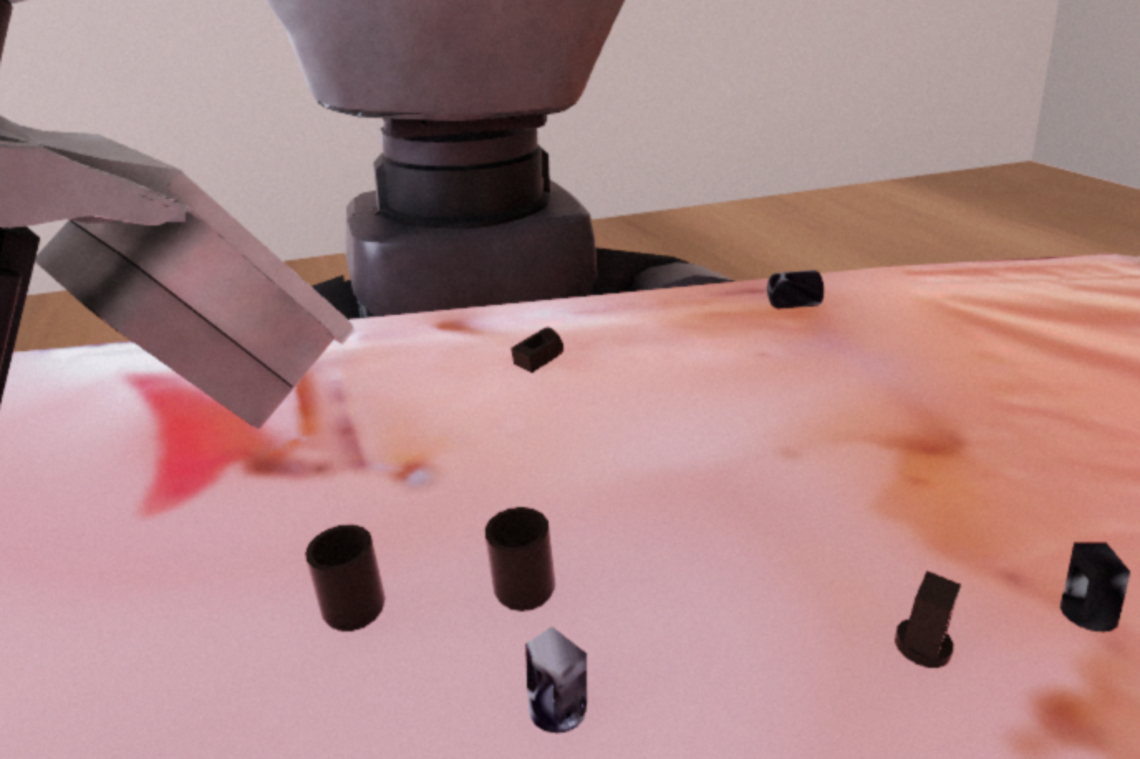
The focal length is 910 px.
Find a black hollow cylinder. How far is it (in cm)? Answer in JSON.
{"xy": [342, 569], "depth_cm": 19.5}
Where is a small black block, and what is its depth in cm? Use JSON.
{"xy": [1099, 564], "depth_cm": 19.6}
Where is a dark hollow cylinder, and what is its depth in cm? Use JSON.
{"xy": [517, 527], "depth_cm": 21.4}
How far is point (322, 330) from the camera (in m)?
0.173
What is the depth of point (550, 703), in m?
0.180
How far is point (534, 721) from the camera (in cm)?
17.9
